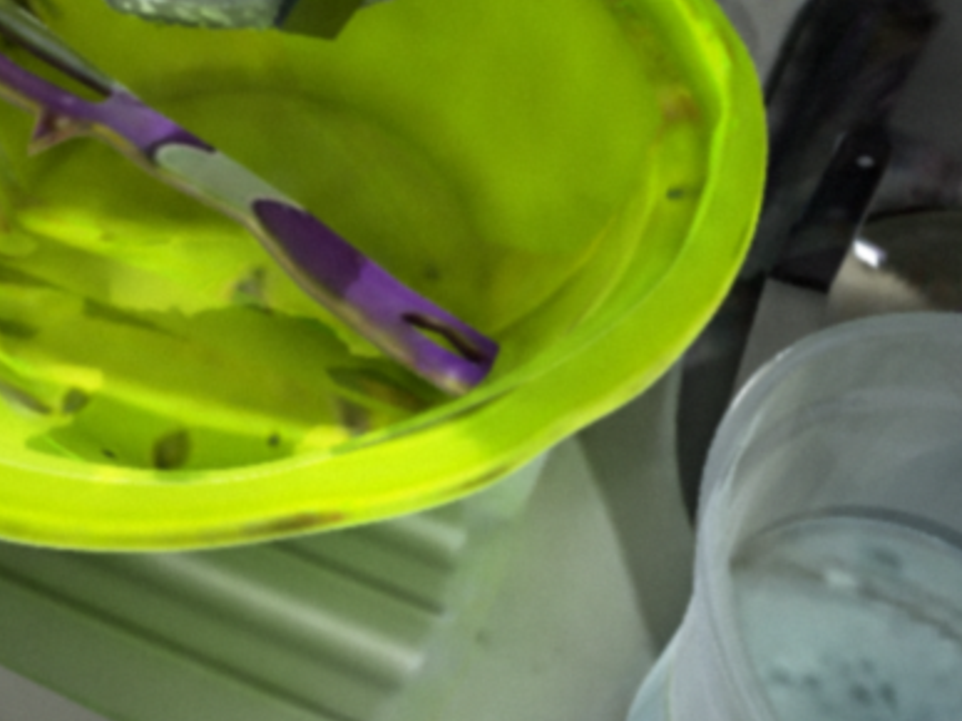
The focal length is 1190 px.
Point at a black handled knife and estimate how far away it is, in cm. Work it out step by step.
Location: (771, 329)
Edge pixels: (776, 262), (832, 286)
Apparent size = √((832 - 776)² + (286 - 262)²) = 61 px
Actual size ≈ 2.4 cm
Depth = focal length · actual size / apparent size = 1190 · 2.4 / 61 = 46.8 cm
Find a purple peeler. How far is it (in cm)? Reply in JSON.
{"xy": [361, 297], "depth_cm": 31.2}
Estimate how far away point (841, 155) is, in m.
0.52
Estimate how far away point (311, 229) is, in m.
0.32
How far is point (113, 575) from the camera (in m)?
0.29
